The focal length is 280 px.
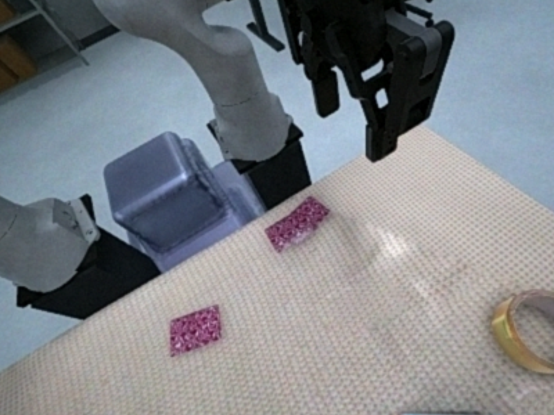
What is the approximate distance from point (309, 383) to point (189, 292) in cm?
25.0

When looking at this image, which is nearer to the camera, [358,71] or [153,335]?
[358,71]

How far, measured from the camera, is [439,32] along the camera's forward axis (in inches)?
4.80

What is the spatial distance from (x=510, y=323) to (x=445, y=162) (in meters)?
0.293

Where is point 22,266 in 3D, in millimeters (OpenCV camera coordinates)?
(-446, 104, 533)

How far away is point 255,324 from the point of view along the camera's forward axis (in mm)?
450

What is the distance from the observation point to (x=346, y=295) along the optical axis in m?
0.434

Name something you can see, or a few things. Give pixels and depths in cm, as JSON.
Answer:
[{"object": "pink patterned square", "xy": [207, 320], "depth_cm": 47.2}]

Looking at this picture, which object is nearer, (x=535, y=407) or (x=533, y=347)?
(x=535, y=407)

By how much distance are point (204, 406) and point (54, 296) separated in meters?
0.404

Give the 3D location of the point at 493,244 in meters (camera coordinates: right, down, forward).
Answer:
(0.332, 0.056, 0.413)

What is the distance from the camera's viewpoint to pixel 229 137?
1.945 feet

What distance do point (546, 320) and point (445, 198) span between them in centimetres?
21.1

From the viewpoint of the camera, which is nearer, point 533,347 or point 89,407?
point 533,347

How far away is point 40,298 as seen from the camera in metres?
0.597

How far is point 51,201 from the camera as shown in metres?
0.630

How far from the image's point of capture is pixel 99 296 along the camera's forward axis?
2.177ft

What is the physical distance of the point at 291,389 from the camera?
0.391 m
